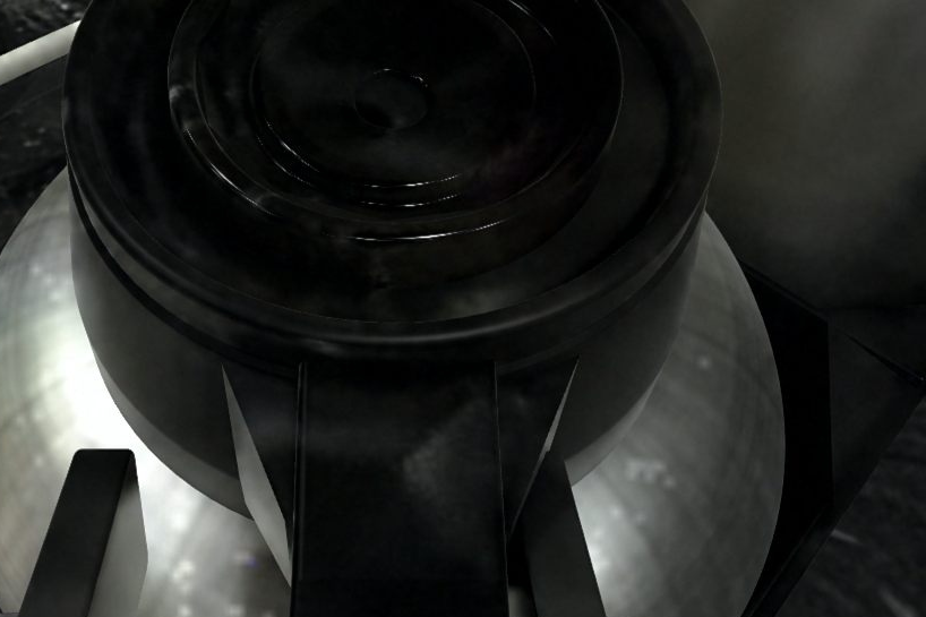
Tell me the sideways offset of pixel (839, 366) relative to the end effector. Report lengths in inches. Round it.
5 in to the right
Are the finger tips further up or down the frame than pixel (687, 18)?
down
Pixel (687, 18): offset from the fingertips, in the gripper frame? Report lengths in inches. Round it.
2 in to the right, 2 in up and 1 in forward
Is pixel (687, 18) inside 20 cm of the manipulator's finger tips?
yes
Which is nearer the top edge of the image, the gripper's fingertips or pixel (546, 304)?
pixel (546, 304)
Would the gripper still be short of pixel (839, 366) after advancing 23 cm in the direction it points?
no
